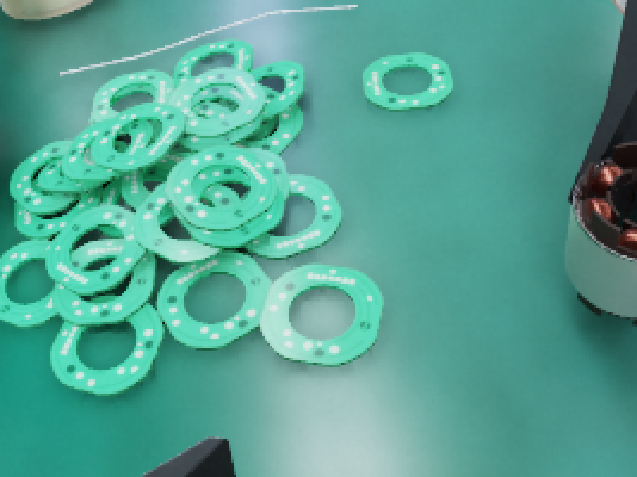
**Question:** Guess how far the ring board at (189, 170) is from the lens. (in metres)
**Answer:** The ring board at (189, 170) sits about 0.303 metres away.

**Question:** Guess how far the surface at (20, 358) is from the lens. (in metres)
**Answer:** The surface at (20, 358) sits about 0.272 metres away.

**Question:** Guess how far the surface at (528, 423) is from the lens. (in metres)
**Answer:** The surface at (528, 423) sits about 0.232 metres away.

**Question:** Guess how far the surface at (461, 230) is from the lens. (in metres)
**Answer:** The surface at (461, 230) sits about 0.288 metres away.

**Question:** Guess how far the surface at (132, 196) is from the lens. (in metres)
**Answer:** The surface at (132, 196) sits about 0.312 metres away.

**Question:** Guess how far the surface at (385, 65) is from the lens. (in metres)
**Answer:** The surface at (385, 65) sits about 0.356 metres away.

